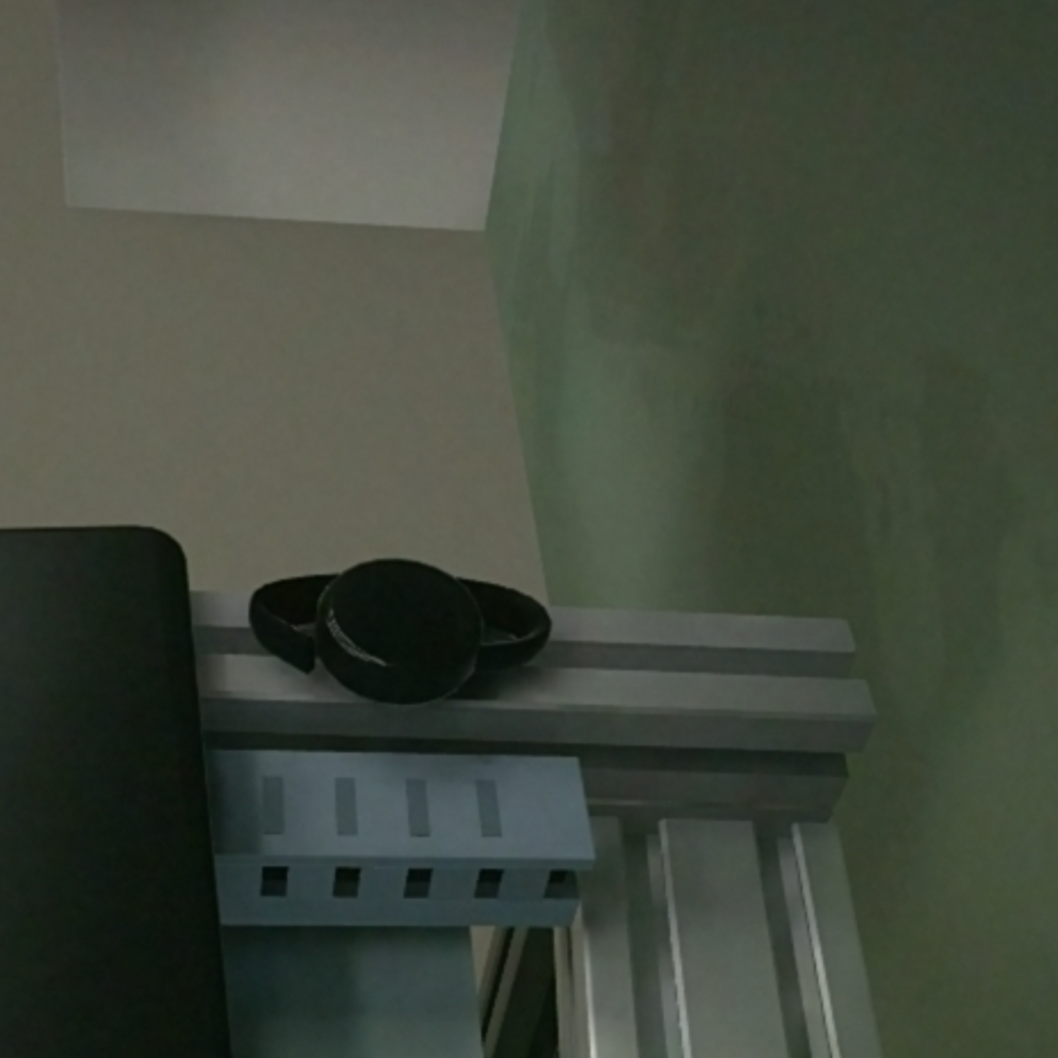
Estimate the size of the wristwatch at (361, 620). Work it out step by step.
True size ≈ 5.5 cm
Opposite edges: (256, 590), (517, 666)
Apparent size = √((517 - 256)² + (666 - 590)²) = 272 px
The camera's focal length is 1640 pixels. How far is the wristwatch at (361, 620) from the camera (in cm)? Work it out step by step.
Depth = focal length × true size / apparent size = 1640 × 5.5 / 272 = 33.2 cm
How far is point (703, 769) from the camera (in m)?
0.35
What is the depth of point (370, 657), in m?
0.32
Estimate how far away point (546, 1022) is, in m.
0.47
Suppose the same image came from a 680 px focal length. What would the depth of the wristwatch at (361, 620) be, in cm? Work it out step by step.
Depth = focal length × true size / apparent size = 680 × 5.5 / 272 = 13.8 cm
